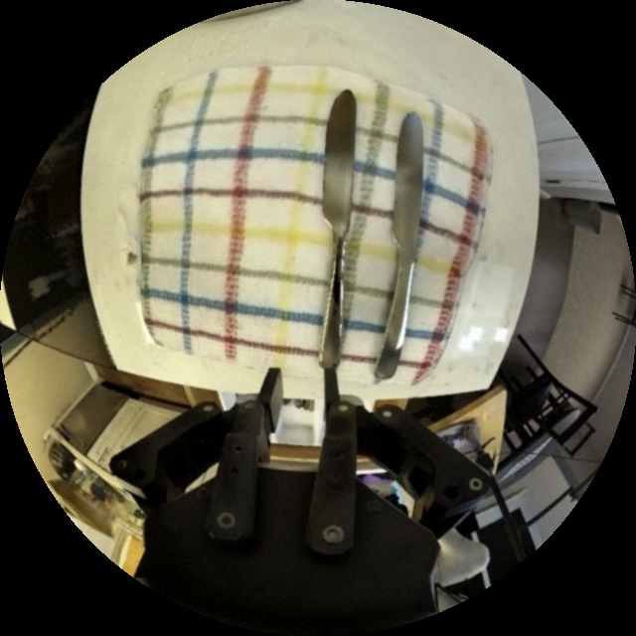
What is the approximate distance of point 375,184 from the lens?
0.125 m

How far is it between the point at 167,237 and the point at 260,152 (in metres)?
0.096

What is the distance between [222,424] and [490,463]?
0.906m

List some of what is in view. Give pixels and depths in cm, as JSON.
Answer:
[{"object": "knife", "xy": [411, 215], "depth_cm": 12.9}, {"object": "white checkered cloth", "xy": [269, 254], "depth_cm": 14.5}]

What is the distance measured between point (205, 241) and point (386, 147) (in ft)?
0.476

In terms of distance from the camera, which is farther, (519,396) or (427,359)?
(519,396)

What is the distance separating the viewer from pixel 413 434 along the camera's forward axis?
0.229 ft

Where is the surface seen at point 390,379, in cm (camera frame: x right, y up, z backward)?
(6.6, -5.6, -18.8)

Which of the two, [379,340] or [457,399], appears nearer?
[379,340]

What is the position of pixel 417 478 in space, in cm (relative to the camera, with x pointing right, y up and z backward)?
(4.1, -6.6, -6.7)

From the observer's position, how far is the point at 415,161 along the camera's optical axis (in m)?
0.113

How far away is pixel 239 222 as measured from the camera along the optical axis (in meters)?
0.135

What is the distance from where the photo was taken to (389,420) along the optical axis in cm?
7.9

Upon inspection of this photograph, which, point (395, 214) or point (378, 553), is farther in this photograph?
point (395, 214)

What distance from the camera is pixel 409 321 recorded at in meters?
0.165

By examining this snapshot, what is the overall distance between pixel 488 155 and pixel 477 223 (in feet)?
0.209

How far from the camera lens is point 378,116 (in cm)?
10.2

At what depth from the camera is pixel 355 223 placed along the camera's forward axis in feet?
0.445
